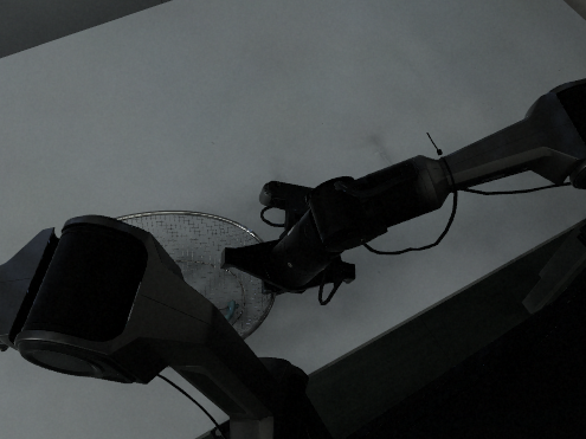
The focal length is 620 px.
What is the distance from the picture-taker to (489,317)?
1.642m

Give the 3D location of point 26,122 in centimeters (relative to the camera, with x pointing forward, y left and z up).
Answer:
(102.2, 42.9, 15.7)

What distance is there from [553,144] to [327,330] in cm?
40.2

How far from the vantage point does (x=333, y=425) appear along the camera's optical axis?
1.505 meters

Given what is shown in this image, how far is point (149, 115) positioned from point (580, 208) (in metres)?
0.702

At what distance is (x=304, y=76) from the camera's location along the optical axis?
3.524ft

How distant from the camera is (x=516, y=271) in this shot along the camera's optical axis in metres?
1.710

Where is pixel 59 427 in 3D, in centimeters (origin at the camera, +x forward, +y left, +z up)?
(77.9, 28.6, -25.6)

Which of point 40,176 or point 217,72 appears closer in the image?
point 40,176

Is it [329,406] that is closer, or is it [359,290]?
[359,290]

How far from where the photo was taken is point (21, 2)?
4.924 ft

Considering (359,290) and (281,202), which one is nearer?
(281,202)

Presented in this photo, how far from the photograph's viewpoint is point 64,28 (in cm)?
161.2

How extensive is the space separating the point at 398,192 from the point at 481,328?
1162 mm

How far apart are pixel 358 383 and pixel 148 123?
876 mm

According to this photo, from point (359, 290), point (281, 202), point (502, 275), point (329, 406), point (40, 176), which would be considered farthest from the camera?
point (502, 275)

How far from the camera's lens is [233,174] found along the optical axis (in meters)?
0.970

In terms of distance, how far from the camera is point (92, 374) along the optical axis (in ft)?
1.367

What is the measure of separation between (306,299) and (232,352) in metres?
0.389

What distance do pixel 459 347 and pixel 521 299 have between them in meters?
0.230

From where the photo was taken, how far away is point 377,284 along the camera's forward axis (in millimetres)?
874

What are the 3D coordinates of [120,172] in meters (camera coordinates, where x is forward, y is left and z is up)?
(0.972, 0.266, 0.073)

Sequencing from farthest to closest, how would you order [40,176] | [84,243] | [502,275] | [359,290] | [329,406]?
[502,275] → [329,406] → [40,176] → [359,290] → [84,243]
